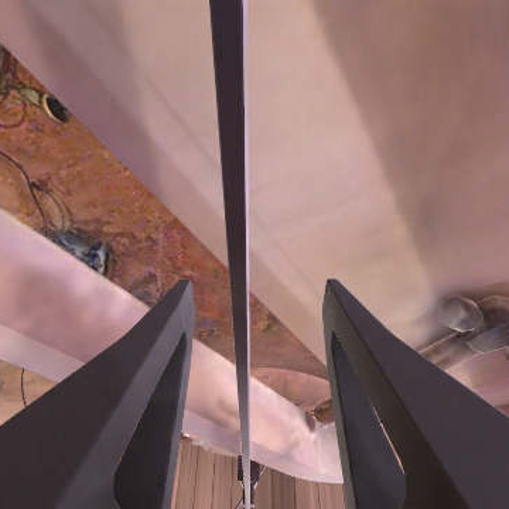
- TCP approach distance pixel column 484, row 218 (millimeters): 151
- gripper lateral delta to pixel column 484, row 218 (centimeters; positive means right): 16
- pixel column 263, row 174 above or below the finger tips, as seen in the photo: above
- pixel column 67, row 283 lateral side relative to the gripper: left
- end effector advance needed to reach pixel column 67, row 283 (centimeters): 14
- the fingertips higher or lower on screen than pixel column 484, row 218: lower
